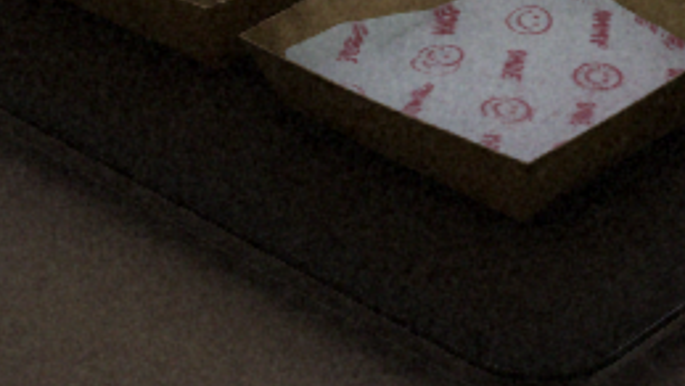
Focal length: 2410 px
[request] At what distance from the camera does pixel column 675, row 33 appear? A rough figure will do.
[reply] roughly 35 in
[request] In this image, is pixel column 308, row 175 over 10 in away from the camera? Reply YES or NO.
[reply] YES
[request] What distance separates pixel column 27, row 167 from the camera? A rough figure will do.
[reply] roughly 33 in
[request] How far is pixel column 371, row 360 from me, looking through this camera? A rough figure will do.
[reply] roughly 29 in
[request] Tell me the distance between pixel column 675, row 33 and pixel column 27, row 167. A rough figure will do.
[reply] roughly 10 in
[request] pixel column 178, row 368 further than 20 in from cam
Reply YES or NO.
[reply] YES
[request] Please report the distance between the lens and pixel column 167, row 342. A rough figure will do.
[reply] roughly 30 in
